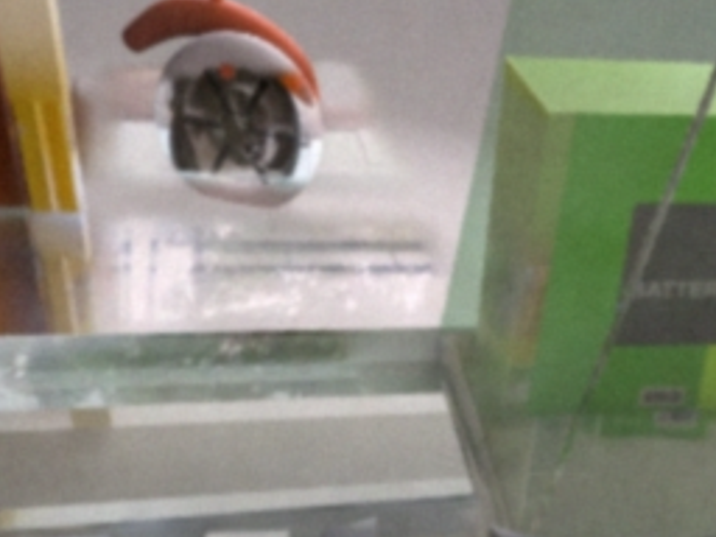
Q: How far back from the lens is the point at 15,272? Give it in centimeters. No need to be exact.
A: Its depth is about 145 centimeters.
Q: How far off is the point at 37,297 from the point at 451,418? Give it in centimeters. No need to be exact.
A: My estimate is 124 centimeters.
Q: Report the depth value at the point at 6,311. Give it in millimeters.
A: It's roughly 1503 millimeters from the lens.
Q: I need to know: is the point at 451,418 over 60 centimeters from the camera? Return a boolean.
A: False
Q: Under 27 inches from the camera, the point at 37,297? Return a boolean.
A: False
